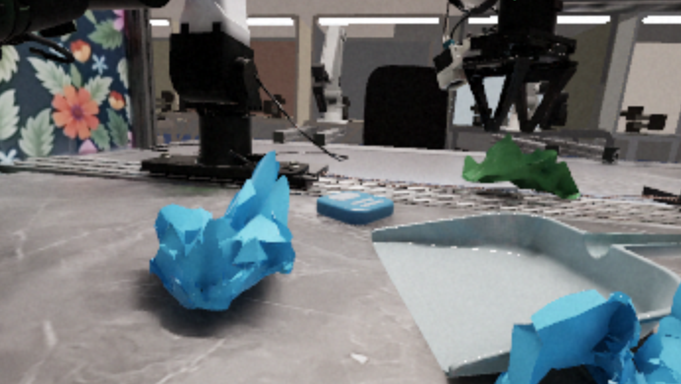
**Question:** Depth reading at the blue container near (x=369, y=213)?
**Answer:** About 278 mm

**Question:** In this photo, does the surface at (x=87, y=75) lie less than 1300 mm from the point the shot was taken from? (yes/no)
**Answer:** Yes

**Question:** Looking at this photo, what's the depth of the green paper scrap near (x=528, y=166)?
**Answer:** About 378 mm

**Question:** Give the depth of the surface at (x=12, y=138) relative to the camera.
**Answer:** About 458 mm

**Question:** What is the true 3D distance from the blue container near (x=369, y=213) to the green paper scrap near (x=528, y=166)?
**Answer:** About 212 mm

